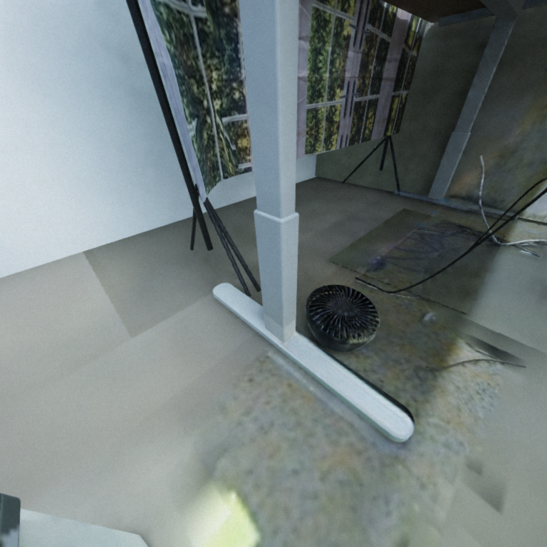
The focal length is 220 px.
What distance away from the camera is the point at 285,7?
25.4 cm

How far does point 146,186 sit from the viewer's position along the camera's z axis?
119.4 centimetres

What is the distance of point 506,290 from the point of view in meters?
0.783

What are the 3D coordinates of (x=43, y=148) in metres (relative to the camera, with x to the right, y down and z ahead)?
(-0.924, -0.502, 0.898)

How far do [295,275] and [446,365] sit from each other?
46.6cm

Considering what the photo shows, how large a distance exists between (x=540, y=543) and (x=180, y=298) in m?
0.950

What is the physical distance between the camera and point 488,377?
547mm

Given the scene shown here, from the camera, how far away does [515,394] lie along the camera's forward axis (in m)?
0.515

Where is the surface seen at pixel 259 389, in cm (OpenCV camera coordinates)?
(-3.4, 28.4, 54.6)

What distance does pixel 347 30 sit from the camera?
80.5cm

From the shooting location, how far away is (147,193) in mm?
1212

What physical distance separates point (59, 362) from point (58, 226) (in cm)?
72.6

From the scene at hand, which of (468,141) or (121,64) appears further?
(468,141)

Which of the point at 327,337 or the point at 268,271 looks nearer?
the point at 268,271

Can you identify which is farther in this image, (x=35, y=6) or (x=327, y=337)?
(x=35, y=6)

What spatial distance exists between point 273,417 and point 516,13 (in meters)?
1.687

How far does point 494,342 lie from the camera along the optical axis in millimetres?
624
